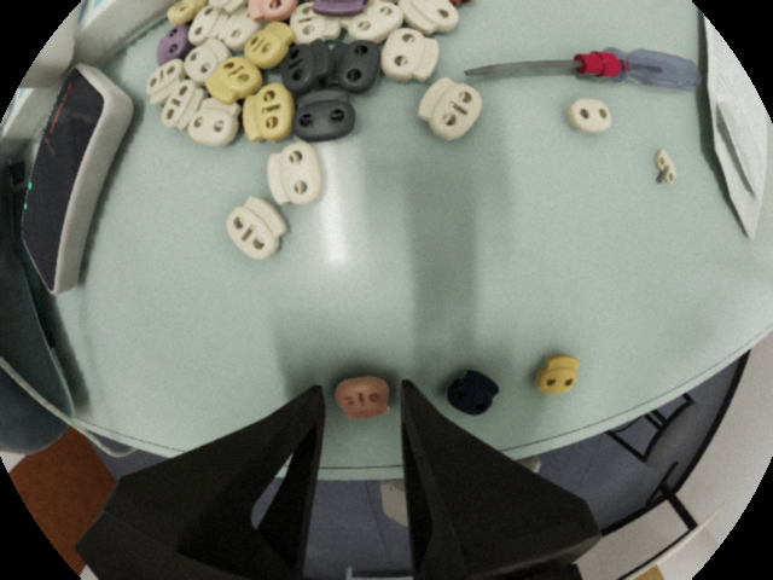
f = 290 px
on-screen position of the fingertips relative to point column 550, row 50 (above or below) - below
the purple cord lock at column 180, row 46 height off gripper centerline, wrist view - up by 13.5 cm
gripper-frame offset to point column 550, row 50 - right by 6.9 cm, up by 13.0 cm and forward by 1.3 cm
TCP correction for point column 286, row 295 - left by 2.5 cm and up by 3.6 cm
